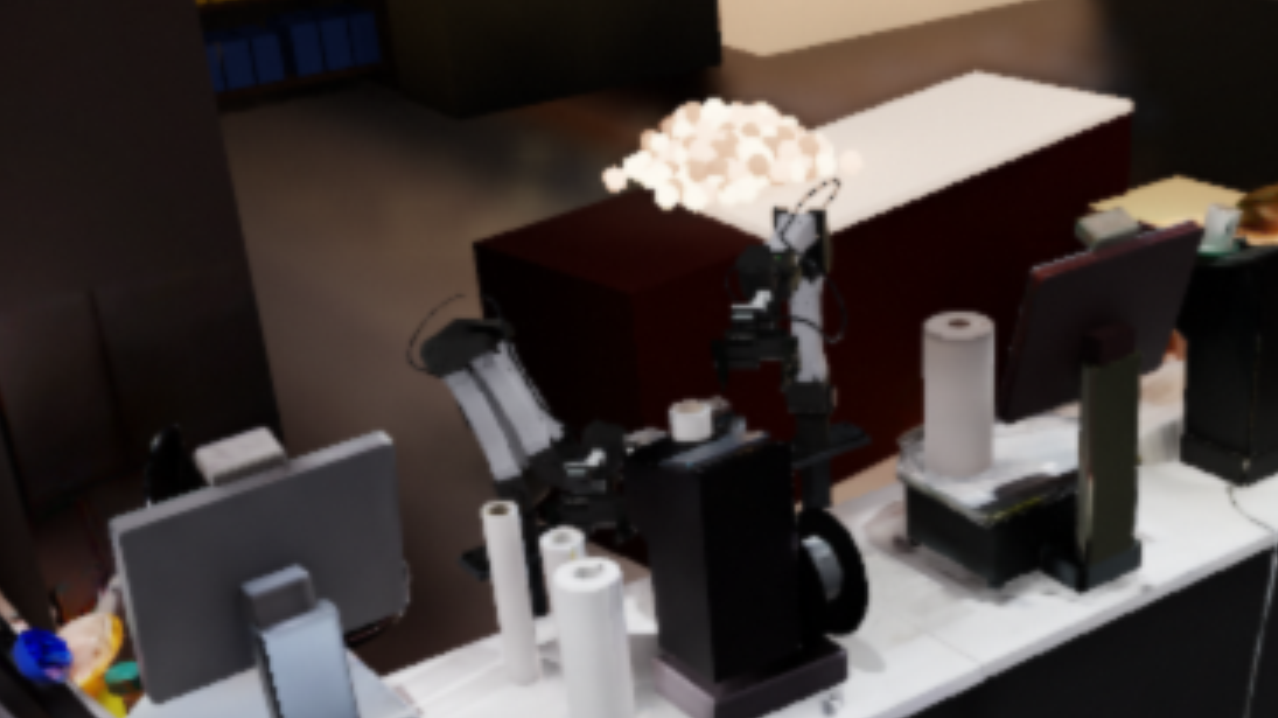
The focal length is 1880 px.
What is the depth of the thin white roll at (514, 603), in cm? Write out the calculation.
Actual size ≈ 29.8 cm
Edge pixels: (498, 501), (527, 685)
Size in the image = √((527 - 498)² + (685 - 501)²) = 186 px
Depth = focal length · actual size / size in the image = 1880 · 29.8 / 186 = 301.2 cm
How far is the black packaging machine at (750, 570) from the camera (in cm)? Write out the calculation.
Actual size ≈ 48.5 cm
Edge pixels: (719, 396), (775, 710)
Size in the image = √((775 - 719)² + (710 - 396)²) = 319 px
Depth = focal length · actual size / size in the image = 1880 · 48.5 / 319 = 285.8 cm
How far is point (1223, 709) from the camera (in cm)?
345.2
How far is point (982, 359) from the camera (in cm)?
306.3
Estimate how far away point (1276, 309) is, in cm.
329.2
